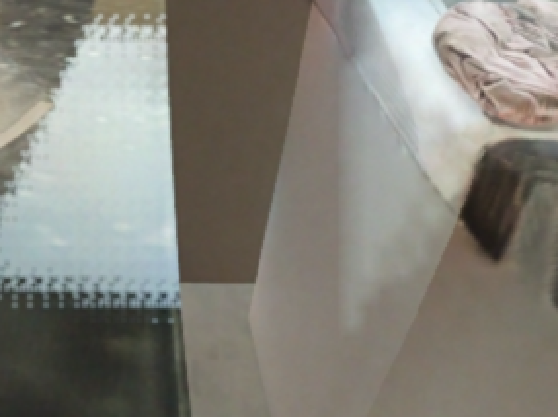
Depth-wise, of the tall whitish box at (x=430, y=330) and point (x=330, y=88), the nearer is the tall whitish box at (x=430, y=330).
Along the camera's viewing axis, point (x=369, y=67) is 73.3cm out.
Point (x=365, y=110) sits 74.8cm from the camera.
